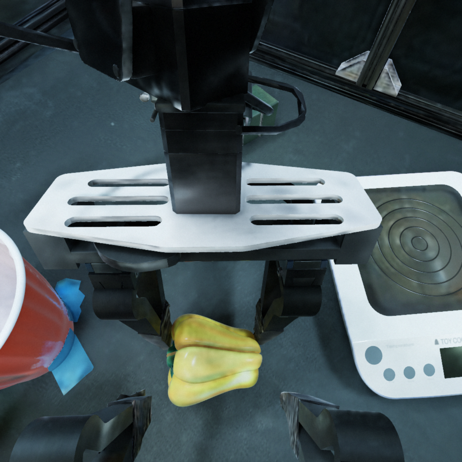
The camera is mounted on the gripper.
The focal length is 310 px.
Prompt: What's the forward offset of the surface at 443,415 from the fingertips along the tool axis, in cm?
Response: 6.6 centimetres

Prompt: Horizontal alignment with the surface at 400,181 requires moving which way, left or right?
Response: Right

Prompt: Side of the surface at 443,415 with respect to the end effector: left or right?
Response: Right

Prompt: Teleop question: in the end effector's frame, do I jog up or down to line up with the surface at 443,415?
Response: Down

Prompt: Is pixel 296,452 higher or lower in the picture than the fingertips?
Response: Lower

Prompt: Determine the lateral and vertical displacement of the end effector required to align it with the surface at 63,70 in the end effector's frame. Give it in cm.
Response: 20.8 centimetres to the left, 32.9 centimetres up

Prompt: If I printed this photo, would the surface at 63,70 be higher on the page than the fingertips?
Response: Yes

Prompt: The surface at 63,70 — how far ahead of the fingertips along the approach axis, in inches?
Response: 7.2 inches

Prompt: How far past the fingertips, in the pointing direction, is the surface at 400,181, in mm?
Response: 96 millimetres

